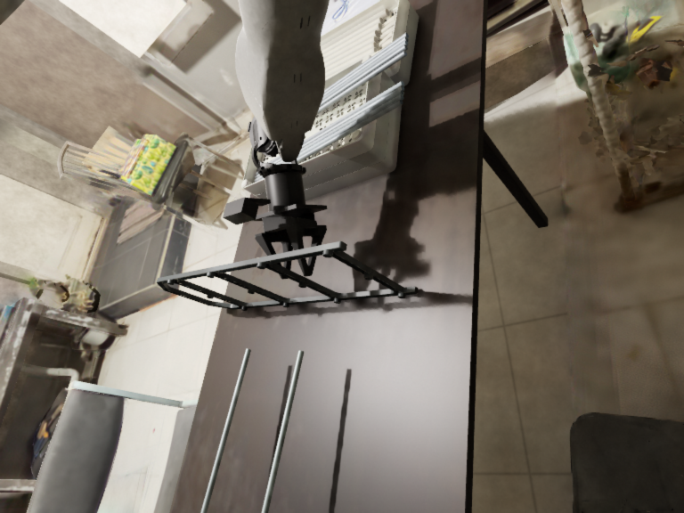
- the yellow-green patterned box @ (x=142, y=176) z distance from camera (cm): 224.9
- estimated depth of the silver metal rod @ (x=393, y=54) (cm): 67.9
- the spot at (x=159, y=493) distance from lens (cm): 143.1
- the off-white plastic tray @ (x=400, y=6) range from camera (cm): 81.3
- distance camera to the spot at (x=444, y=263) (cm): 61.0
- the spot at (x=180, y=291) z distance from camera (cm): 85.2
